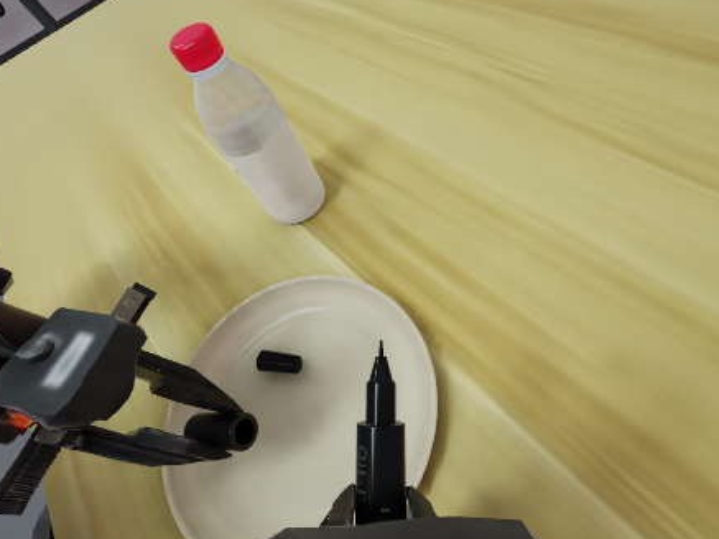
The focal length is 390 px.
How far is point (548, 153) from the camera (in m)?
0.346
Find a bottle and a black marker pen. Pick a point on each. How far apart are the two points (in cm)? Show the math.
Bottle: pixel (234, 119), depth ≈ 27.9 cm
Black marker pen: pixel (384, 477), depth ≈ 12.2 cm
Offset in the image plane ≈ 20.2 cm
Depth offset = 27.9 - 12.2 = 15.7 cm
Distance = √(offset in the image plane² + depth offset²) = √(20.2² + 15.7²) = 25.6 cm
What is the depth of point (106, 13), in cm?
83.2
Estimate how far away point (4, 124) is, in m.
0.670
